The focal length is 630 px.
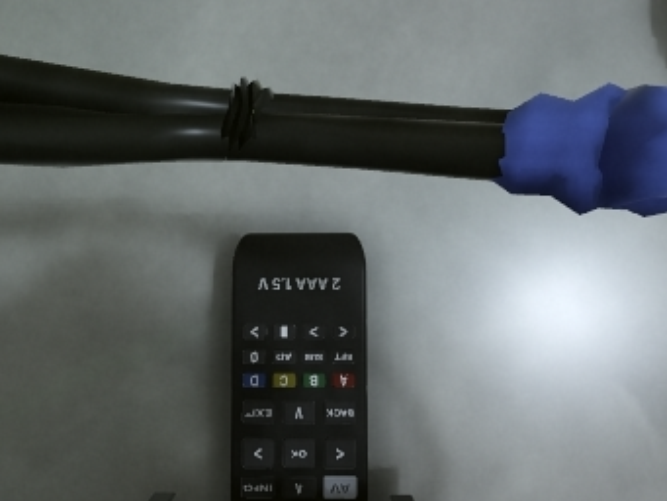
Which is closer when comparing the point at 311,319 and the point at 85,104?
the point at 85,104

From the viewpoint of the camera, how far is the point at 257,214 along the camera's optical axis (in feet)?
0.707

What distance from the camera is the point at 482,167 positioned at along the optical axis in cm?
7.0

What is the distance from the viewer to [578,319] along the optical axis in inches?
8.46

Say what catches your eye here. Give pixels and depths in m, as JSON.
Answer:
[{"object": "black remote control", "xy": [292, 382], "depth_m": 0.188}]

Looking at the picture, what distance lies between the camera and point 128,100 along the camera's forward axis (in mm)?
71

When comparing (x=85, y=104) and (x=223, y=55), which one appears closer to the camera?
(x=85, y=104)

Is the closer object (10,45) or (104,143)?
(104,143)

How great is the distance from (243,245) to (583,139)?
14.1 centimetres

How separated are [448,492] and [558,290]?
7.7 centimetres

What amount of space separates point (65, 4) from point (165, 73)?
0.142 ft

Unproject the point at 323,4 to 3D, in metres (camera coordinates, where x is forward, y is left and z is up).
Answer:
(0.221, 0.004, 0.085)

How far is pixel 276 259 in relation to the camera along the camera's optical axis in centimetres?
19.2

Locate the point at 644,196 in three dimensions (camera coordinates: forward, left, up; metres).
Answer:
(0.062, -0.030, 0.005)

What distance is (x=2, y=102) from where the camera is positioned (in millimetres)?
62

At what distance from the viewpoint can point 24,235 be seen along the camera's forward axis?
0.700 ft

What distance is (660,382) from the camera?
21.4 centimetres
